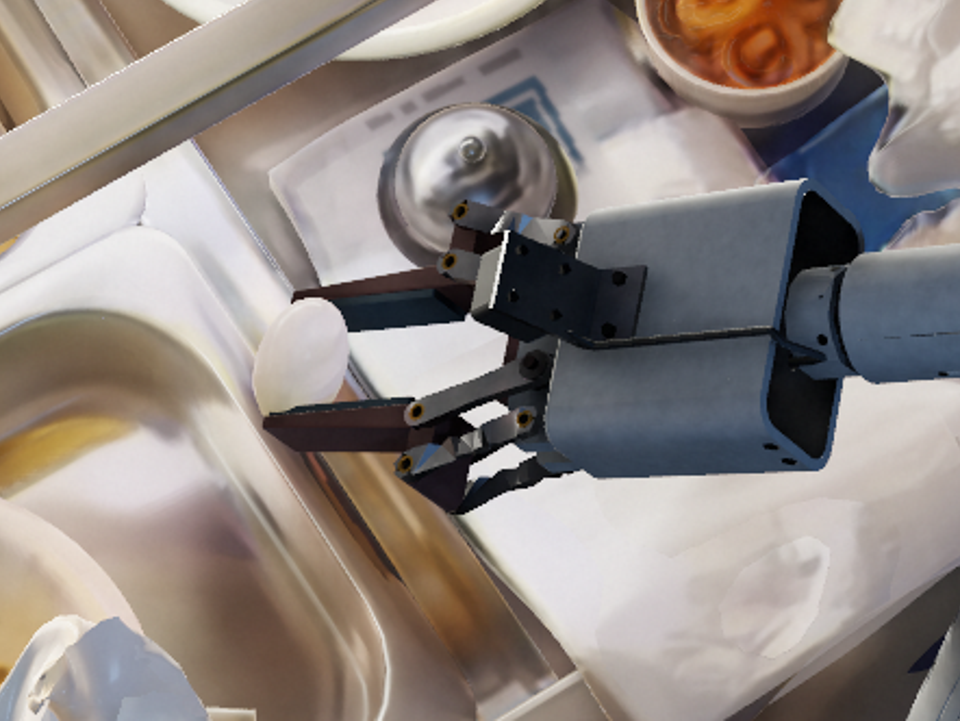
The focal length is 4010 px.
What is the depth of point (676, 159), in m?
1.734
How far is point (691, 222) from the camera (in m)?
1.248
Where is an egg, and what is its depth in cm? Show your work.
Pixel: (289, 370)
Edges: (254, 363), (349, 344)
Size in the image = √((349 − 254)² + (363 − 344)²) = 97 px
True size ≈ 3.2 cm
Distance = focal length × true size / size in the image = 4010 × 3.2 / 97 = 132.3 cm
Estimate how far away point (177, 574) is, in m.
1.669
